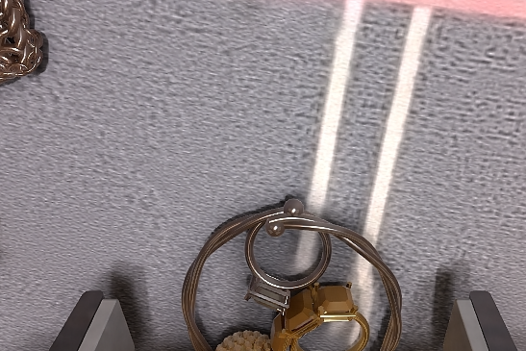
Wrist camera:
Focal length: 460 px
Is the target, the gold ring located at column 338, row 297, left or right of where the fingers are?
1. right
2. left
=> 1
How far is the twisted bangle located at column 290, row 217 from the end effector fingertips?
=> 1 inch
